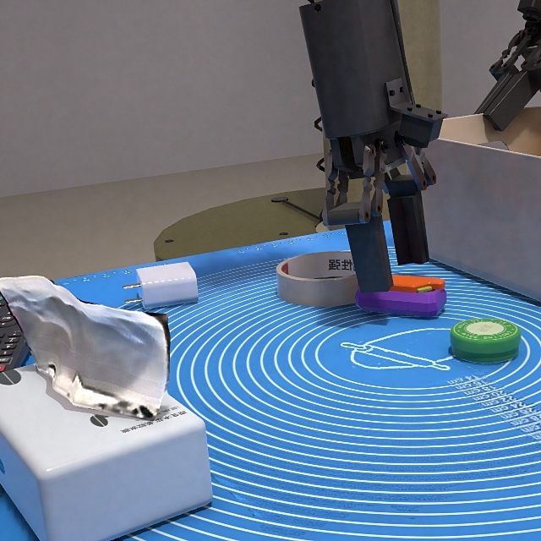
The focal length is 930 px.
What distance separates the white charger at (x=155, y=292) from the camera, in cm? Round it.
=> 76 centimetres
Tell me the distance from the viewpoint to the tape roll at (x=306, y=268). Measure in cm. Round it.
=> 81 centimetres
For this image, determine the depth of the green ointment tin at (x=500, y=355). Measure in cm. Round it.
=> 60 centimetres
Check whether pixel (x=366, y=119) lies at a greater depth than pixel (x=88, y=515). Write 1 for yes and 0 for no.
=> 1
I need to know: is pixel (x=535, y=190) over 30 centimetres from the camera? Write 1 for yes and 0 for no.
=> 1
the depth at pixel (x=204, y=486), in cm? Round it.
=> 46 centimetres
